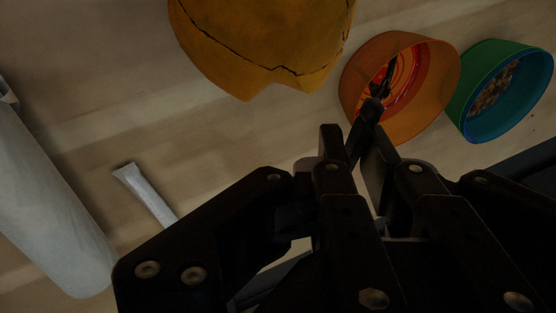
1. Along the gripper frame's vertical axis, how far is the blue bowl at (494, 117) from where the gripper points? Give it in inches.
Down: 4.2 in.
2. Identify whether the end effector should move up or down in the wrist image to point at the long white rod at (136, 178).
Down.
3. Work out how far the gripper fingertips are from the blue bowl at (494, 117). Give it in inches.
15.8 in.
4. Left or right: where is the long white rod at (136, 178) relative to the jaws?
Left.
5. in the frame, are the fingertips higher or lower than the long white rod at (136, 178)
Higher.
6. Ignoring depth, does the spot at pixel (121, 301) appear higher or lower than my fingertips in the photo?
Lower.
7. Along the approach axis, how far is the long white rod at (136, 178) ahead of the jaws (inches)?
5.6 in.
